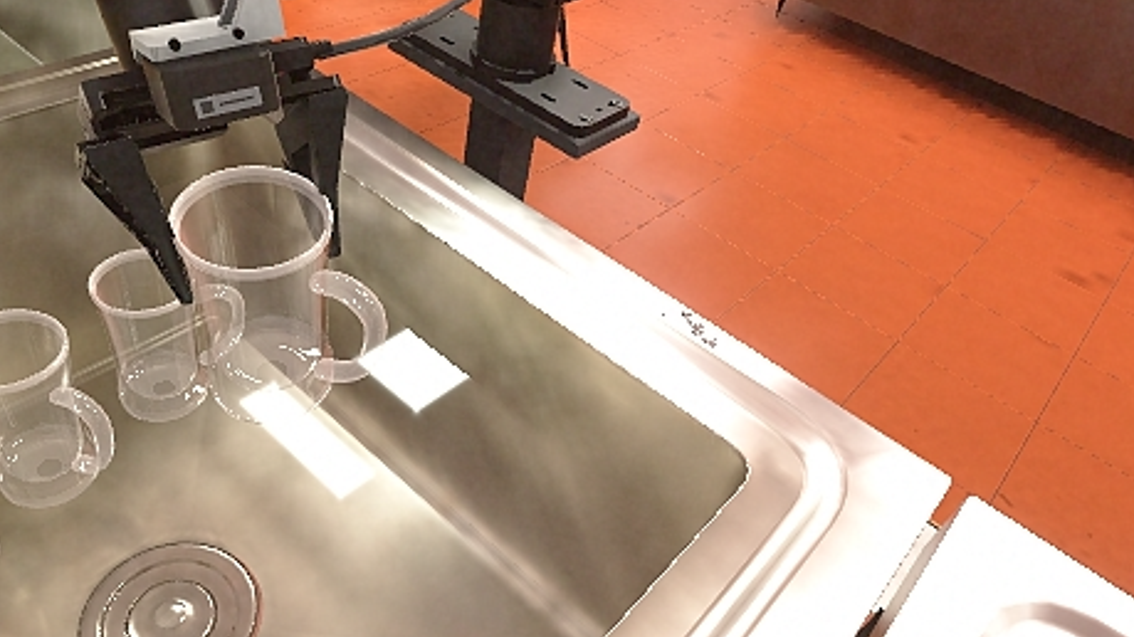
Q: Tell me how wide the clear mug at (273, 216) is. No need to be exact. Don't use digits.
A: seven centimetres
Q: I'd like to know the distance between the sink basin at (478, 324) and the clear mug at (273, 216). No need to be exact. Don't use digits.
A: sixteen centimetres
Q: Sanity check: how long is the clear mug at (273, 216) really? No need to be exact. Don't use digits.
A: fourteen centimetres
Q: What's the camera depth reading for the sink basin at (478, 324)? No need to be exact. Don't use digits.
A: fifty-five centimetres
